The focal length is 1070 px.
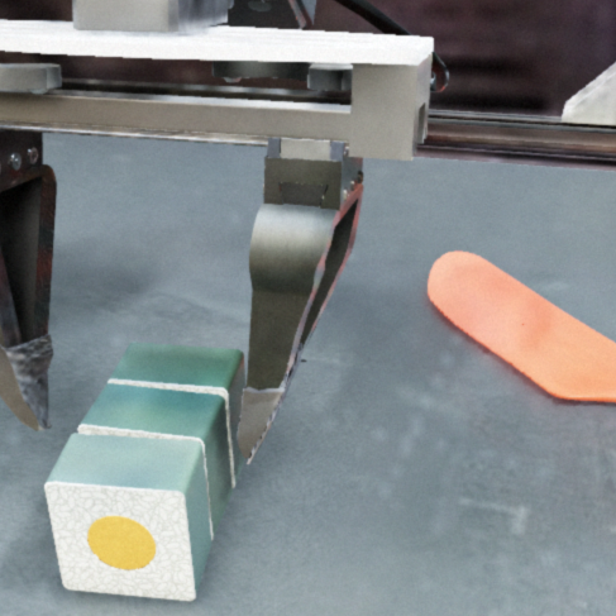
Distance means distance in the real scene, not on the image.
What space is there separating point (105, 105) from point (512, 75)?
0.317m

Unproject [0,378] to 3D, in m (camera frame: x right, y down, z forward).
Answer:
(-0.088, 0.020, 0.303)

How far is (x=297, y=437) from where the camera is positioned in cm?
34.5

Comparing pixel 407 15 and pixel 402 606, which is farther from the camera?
pixel 407 15

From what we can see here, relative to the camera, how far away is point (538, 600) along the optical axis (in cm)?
28.3

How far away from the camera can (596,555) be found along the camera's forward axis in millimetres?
297

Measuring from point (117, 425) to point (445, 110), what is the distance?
0.317 meters

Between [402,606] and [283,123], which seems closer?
[283,123]

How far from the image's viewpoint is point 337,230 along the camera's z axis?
0.299 m

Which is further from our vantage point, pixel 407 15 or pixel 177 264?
pixel 407 15

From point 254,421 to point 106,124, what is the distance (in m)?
0.089

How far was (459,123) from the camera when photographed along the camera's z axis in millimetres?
534

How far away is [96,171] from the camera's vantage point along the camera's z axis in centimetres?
54.6

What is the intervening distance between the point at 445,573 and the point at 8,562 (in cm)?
12.1

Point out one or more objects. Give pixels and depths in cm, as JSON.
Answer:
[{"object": "teal block", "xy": [146, 543], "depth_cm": 27.5}, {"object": "toy knife", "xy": [495, 319], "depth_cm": 40.0}]

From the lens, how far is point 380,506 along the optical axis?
0.316 metres

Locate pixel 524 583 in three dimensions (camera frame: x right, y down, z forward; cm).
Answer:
(5.6, 7.2, 28.8)

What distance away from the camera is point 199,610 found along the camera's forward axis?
0.281 meters
